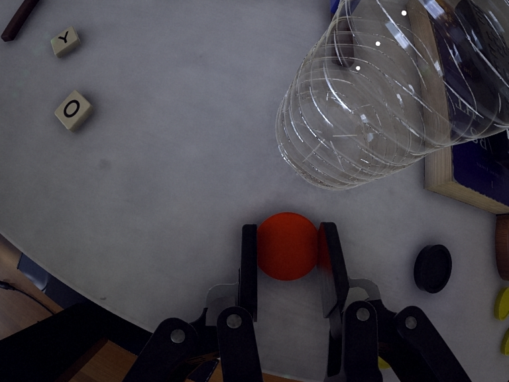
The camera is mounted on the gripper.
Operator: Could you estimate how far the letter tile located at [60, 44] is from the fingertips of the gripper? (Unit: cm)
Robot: 19 cm
